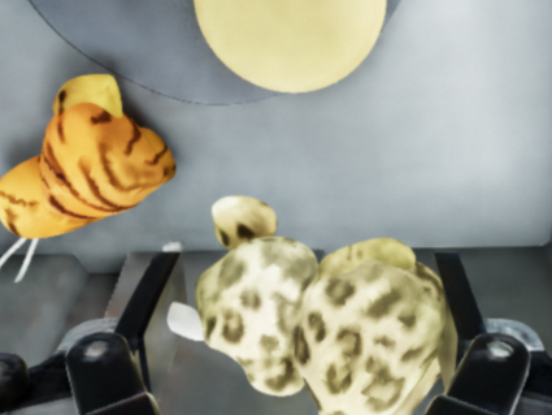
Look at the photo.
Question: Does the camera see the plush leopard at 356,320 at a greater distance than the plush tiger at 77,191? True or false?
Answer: false

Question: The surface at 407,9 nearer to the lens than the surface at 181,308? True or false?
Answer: false

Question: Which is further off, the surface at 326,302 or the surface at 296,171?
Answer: the surface at 296,171

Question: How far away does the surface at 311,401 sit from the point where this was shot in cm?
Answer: approx. 22.6 cm

